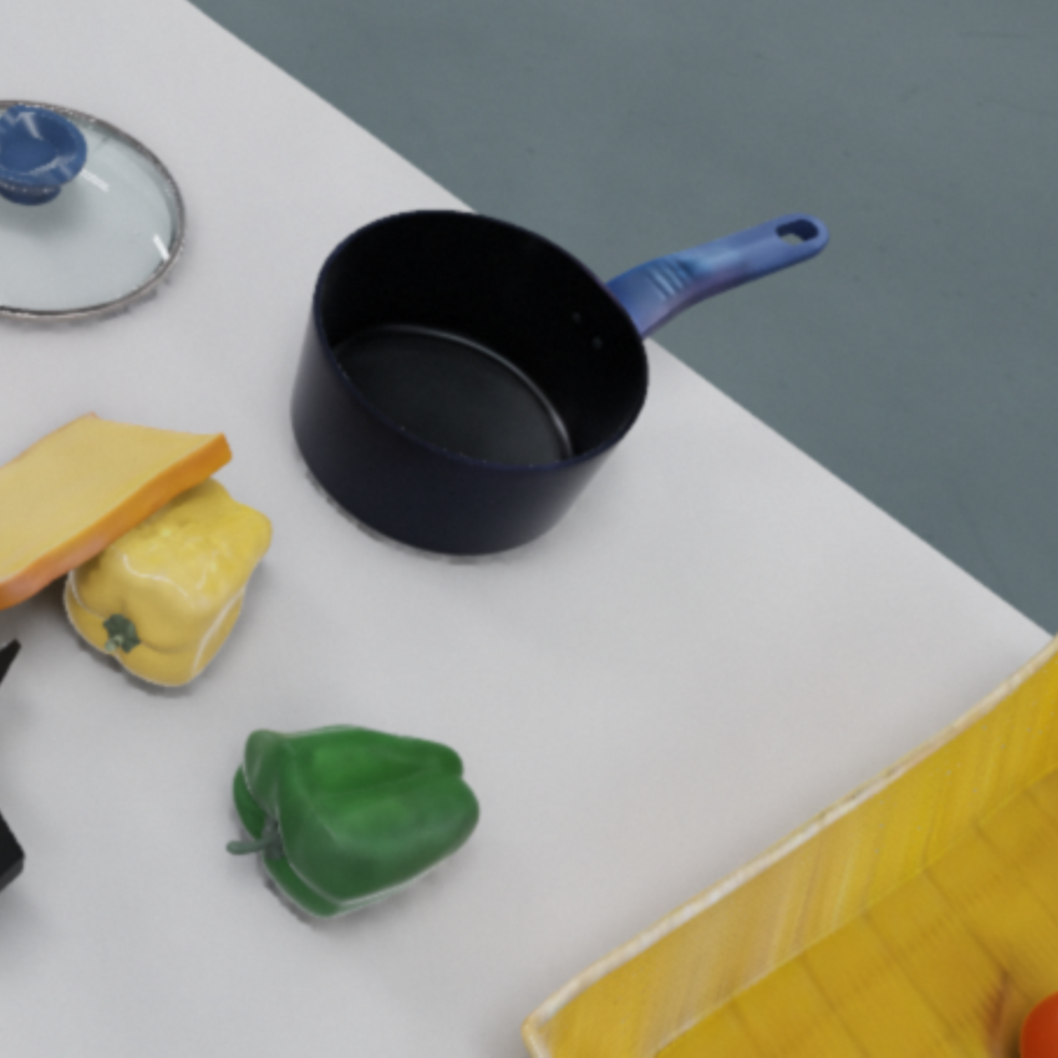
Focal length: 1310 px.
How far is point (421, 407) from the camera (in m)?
0.720
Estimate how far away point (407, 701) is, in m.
0.615
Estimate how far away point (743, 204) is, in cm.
219.9
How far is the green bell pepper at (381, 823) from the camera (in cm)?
53.6
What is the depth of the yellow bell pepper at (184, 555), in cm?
57.9
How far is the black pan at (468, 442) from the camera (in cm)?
70.6
